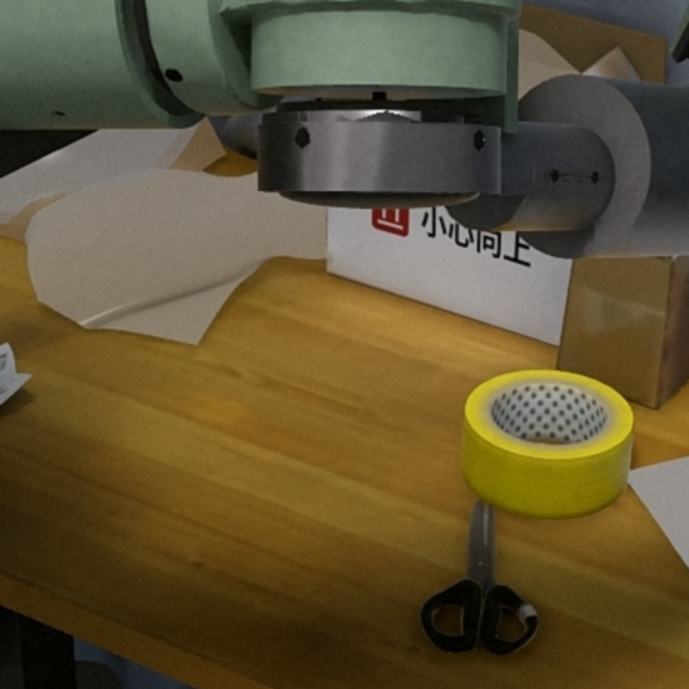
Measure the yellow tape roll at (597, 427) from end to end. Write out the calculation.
True size ≈ 11.1 cm
Opposite edges: (462, 440), (630, 449)
Size in pixels = √((630 − 462)² + (449 − 440)²) = 168 px
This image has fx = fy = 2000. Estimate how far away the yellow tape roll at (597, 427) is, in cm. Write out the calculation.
Depth = focal length × true size / size in pixels = 2000 × 11.1 / 168 = 132.1 cm
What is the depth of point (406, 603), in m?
1.22
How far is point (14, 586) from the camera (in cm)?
123.0
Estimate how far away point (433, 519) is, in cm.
129.9
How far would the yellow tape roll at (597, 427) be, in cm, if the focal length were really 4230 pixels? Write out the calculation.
Depth = focal length × true size / size in pixels = 4230 × 11.1 / 168 = 279.5 cm
